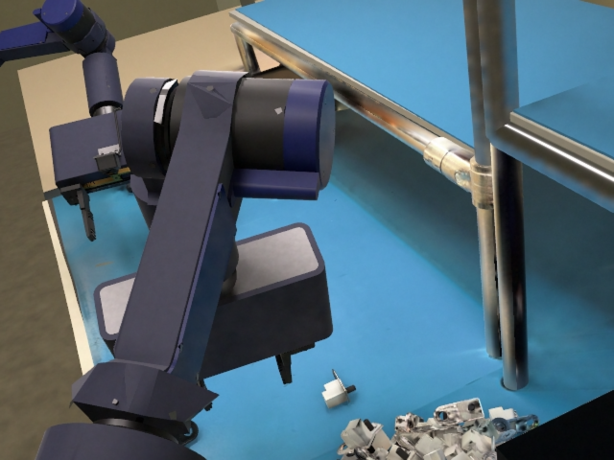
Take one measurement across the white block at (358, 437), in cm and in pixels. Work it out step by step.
Real span: about 2.9 cm
Edge pixels: (341, 437), (375, 437)
Span in the image = 375 - 341 = 34 px
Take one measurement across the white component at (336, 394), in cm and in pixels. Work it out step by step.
Real span: about 2.9 cm
Edge pixels: (329, 409), (342, 382)
Span in the image = sqrt((342 - 329)^2 + (409 - 382)^2) = 30 px
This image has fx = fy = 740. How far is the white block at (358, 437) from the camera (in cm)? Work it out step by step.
Distance = focal length * real span / span in the image = 740 * 2.9 / 34 = 63.1 cm
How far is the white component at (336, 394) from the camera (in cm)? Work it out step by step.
Distance = focal length * real span / span in the image = 740 * 2.9 / 30 = 71.5 cm
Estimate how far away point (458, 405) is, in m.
0.618
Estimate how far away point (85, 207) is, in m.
0.921
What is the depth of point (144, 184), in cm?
40.1
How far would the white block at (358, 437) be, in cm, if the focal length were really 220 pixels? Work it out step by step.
Distance = focal length * real span / span in the image = 220 * 2.9 / 34 = 18.8 cm
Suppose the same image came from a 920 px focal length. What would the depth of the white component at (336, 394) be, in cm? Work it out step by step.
Distance = focal length * real span / span in the image = 920 * 2.9 / 30 = 88.9 cm
